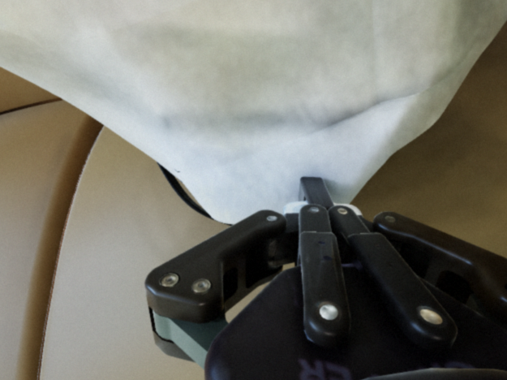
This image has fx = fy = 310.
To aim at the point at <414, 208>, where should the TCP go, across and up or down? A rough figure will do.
3 inches right and 1 inch down

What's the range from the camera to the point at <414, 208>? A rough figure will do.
9 inches

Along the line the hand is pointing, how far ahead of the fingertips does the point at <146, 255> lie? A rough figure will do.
2 inches

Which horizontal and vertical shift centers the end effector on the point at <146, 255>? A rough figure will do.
5 inches left and 3 inches down

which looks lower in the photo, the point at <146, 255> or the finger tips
the point at <146, 255>

